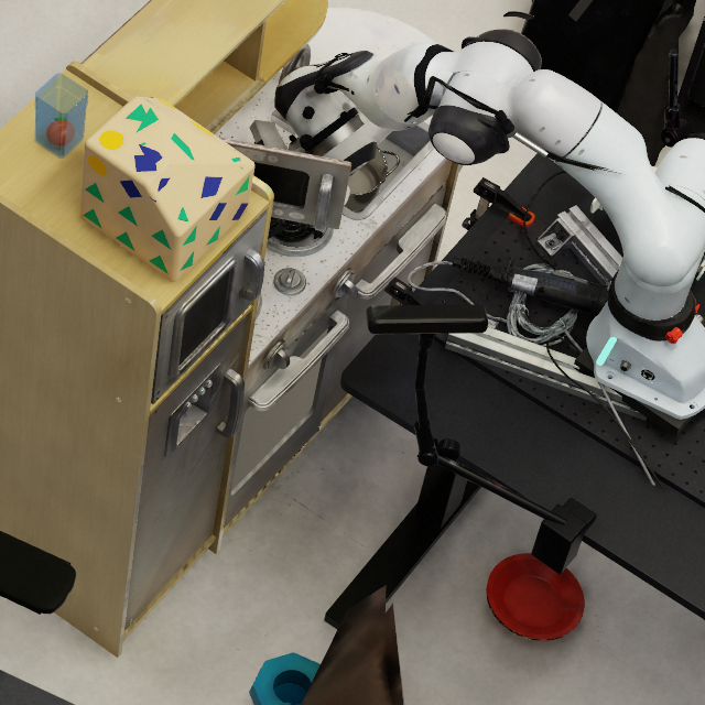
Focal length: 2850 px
Which lies at a shorter distance from the camera: the freezer door at (x=208, y=323) or the red dish at (x=525, y=590)?
The freezer door

camera to the grey cable at (x=513, y=307) distance pls
14.7 feet

Estimate the camera's range to the large multicolour block at (x=201, y=179).
13.2 feet

Need depth of the surface at (x=143, y=68) from the camera.
14.2 feet

Estimate the camera's range to the black cylinder at (x=528, y=282).
14.7 feet

